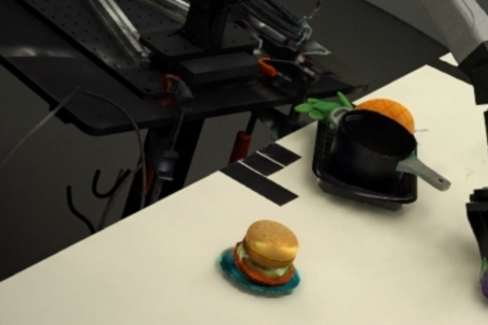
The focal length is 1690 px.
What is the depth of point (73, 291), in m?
1.966
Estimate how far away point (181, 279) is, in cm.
205.7
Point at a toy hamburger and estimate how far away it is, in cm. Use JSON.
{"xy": [279, 244], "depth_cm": 206.6}
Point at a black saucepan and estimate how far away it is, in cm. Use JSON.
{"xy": [369, 158], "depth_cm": 233.2}
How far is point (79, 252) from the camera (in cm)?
204.3
